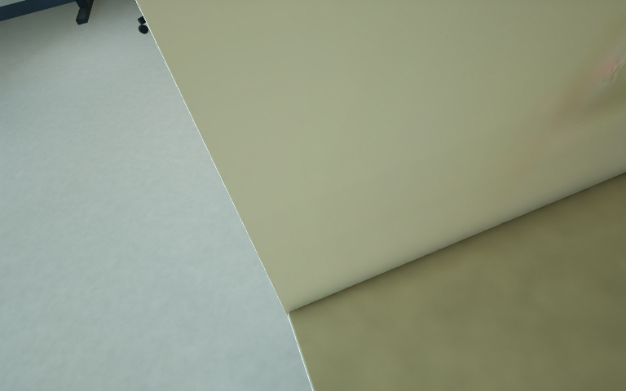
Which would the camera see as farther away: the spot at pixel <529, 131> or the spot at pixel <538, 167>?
The spot at pixel <538, 167> is the farther one.
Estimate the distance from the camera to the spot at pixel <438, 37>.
14.8 centimetres.
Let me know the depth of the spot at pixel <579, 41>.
17.9 centimetres, roughly.
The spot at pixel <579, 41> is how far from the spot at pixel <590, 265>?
I'd say 16.4 centimetres.
